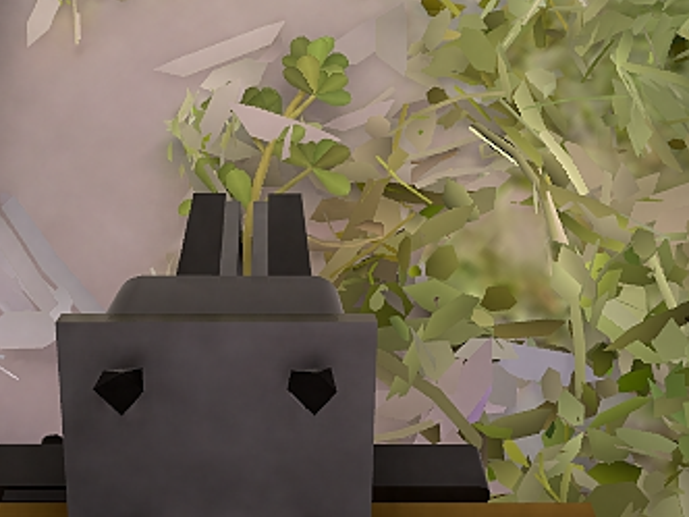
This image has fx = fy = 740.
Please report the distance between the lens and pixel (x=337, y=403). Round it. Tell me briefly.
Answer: In this image, the depth of pixel (x=337, y=403) is roughly 6 centimetres.
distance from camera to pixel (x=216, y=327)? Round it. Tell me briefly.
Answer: Seen from the camera, pixel (x=216, y=327) lies at a depth of 6 centimetres.
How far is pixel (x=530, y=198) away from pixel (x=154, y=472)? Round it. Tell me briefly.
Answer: The actual distance between pixel (x=530, y=198) and pixel (x=154, y=472) is close to 13 centimetres.
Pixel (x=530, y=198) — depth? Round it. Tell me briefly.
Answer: The distance between the lens and pixel (x=530, y=198) is 18 centimetres.
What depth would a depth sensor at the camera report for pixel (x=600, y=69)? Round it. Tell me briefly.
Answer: Along the camera's viewing axis, pixel (x=600, y=69) is 19 centimetres out.
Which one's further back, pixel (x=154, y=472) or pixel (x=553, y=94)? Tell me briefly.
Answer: Of pixel (x=154, y=472) and pixel (x=553, y=94), the camera is farther from pixel (x=553, y=94).
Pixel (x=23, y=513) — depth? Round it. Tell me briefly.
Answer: From where the picture was taken, pixel (x=23, y=513) is about 9 centimetres away.
